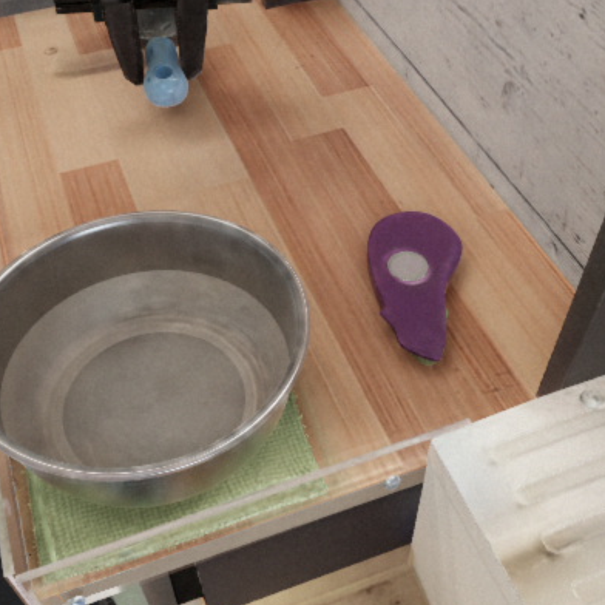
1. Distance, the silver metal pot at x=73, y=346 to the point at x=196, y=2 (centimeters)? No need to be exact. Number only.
19
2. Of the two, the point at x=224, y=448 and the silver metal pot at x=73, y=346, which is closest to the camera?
point at x=224, y=448
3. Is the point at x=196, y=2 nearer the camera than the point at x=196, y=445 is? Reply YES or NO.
NO.
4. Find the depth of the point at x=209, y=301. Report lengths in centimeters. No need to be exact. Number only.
33
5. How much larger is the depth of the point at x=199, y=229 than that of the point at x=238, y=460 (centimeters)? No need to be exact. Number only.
5
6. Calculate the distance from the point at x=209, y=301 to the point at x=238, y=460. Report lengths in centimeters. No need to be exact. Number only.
9
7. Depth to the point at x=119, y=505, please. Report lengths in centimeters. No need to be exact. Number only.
26
